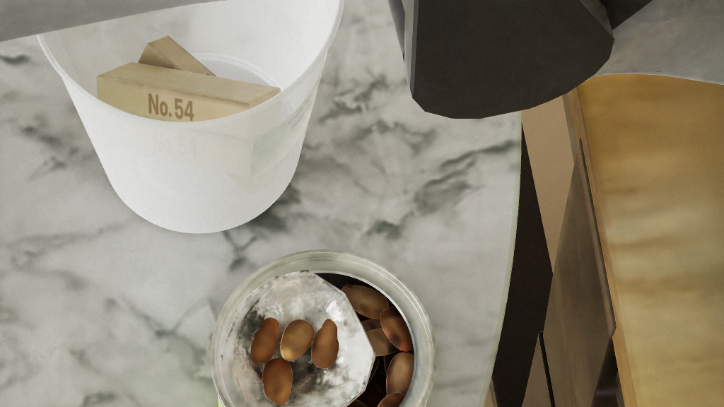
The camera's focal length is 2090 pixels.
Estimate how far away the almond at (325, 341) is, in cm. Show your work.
Real size ≈ 2.0 cm
Edges: (321, 367), (330, 319)
Apparent size = √((330 − 321)² + (367 − 319)²) = 49 px
Distance from the camera = focal length × real size ÷ apparent size = 2090 × 2.0 ÷ 49 = 85.3 cm
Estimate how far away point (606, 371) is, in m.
0.963
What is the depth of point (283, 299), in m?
0.811
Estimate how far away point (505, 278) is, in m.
0.874
